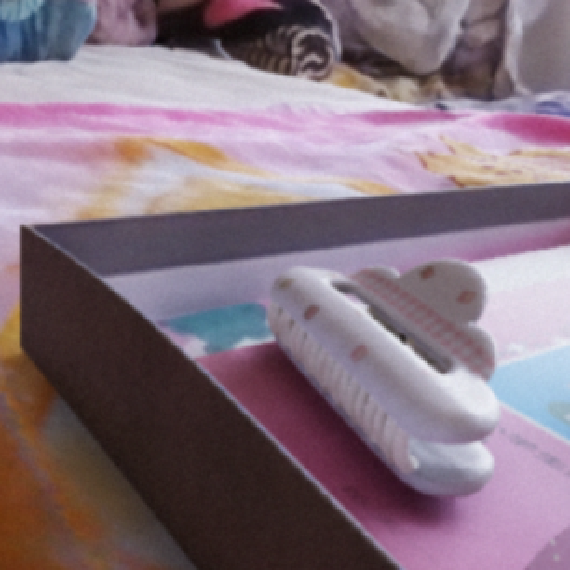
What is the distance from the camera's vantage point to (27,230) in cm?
18.2

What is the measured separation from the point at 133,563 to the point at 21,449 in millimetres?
43

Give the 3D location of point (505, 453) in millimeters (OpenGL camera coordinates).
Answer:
(52, -40, -174)

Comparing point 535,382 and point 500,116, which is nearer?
point 535,382

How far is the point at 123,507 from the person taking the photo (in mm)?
145

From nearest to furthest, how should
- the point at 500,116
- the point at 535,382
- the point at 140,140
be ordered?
the point at 535,382 → the point at 140,140 → the point at 500,116

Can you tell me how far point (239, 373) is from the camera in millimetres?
189

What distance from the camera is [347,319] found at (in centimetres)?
17.2

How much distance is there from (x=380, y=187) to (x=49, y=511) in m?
0.375

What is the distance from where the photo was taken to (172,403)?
131mm

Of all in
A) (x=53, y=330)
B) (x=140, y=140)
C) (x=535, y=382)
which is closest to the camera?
(x=53, y=330)

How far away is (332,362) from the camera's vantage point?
16.9 cm

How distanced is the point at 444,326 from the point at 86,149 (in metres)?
0.339

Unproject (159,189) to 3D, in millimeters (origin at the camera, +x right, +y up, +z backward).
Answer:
(-72, 55, -395)

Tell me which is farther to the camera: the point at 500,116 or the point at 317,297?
the point at 500,116

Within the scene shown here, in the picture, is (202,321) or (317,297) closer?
(317,297)

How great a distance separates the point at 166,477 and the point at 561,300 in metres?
0.194

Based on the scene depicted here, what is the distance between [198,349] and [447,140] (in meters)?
0.512

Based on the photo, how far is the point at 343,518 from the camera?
92 mm

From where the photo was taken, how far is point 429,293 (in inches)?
7.02

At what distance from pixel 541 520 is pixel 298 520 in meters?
0.074

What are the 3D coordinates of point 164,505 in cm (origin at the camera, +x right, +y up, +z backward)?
(-2.4, -4.4, -13.8)

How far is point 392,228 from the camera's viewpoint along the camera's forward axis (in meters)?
0.285
